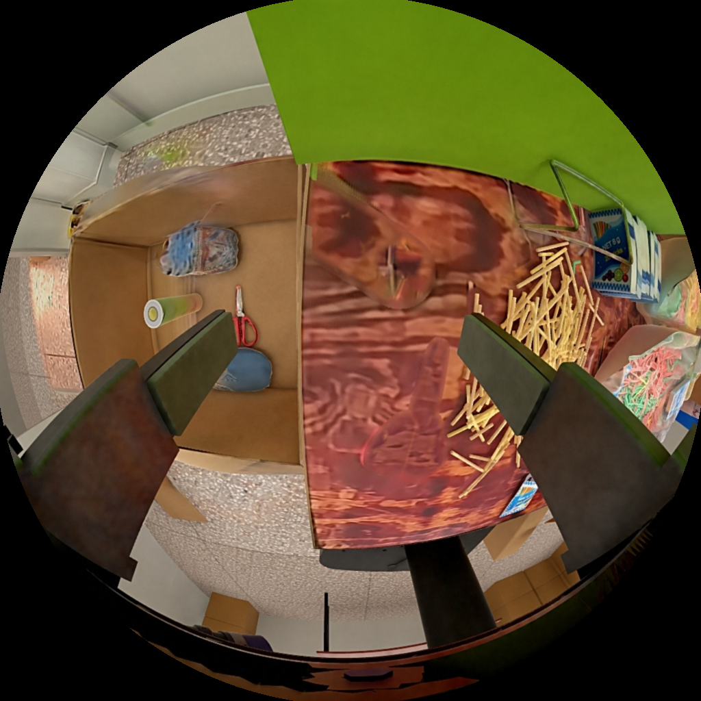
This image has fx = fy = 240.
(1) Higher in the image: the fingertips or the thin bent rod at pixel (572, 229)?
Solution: the thin bent rod at pixel (572, 229)
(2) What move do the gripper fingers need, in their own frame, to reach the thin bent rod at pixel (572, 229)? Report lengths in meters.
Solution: right 0.201, up 0.069, forward 0.083
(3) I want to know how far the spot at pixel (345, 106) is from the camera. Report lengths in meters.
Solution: 0.096
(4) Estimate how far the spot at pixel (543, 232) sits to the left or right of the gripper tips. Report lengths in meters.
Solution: right 0.215
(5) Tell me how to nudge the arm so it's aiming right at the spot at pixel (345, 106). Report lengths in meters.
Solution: left 0.001, up 0.123
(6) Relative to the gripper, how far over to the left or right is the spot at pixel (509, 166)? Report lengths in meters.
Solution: right 0.153
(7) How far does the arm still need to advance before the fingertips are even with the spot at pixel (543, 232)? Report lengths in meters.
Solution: 0.138
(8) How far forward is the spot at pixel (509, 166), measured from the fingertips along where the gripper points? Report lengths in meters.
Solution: 0.126
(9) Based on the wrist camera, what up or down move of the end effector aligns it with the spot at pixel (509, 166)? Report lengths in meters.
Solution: up 0.120
